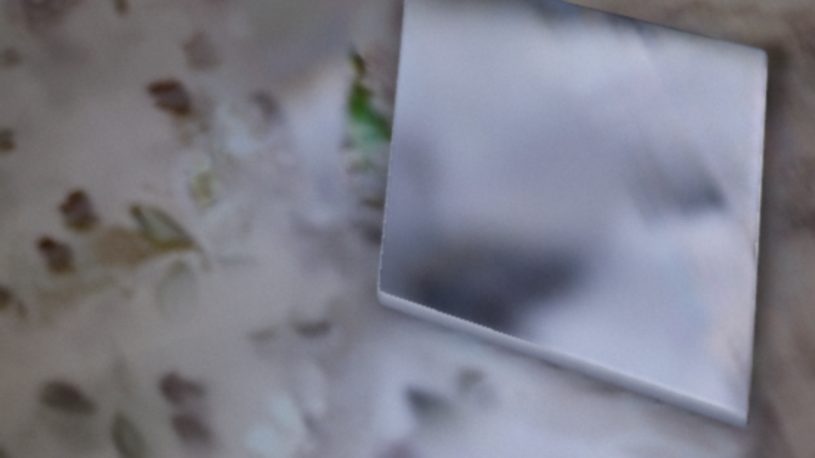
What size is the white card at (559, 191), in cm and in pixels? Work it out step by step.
True size: about 5.0 cm
Opposite edges: (390, 151), (758, 239)
Size in the image = sqrt((758 - 390)^2 + (239 - 151)^2) = 378 px
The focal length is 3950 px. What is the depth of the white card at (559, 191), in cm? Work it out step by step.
Distance = focal length * true size / size in the image = 3950 * 5.0 / 378 = 52.2 cm
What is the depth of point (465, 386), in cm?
50.2
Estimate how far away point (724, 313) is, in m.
0.50
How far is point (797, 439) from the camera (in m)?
0.50
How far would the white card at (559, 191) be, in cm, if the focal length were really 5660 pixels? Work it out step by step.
Distance = focal length * true size / size in the image = 5660 * 5.0 / 378 = 74.9 cm
